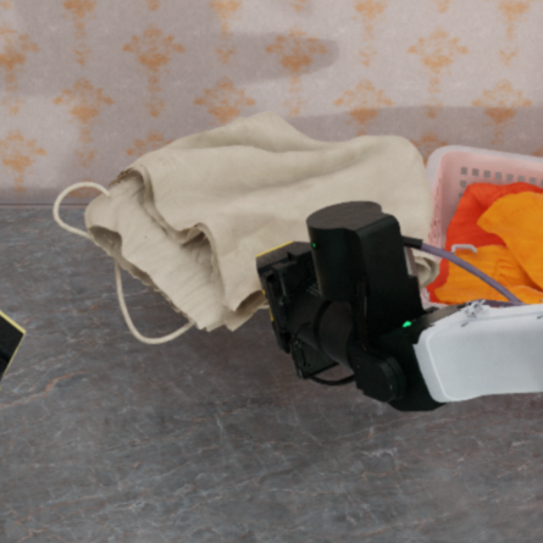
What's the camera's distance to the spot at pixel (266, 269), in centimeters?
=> 147 cm
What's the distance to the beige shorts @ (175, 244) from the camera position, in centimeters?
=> 160 cm
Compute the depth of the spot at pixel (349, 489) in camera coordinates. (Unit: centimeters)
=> 159 cm
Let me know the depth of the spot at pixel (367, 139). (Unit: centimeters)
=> 169 cm
